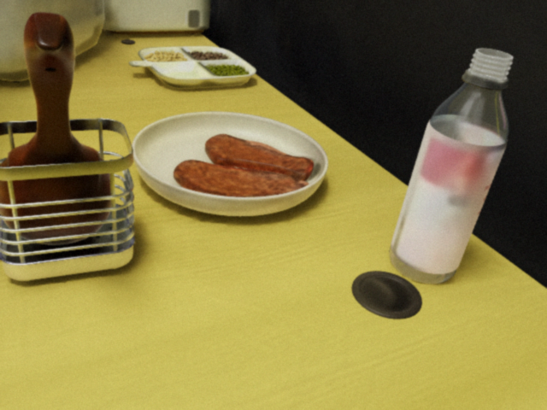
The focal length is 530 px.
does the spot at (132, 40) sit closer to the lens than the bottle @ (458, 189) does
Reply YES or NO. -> NO.
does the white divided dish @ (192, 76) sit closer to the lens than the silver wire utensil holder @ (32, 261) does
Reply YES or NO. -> NO.
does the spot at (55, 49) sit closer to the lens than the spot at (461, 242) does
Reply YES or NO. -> YES.
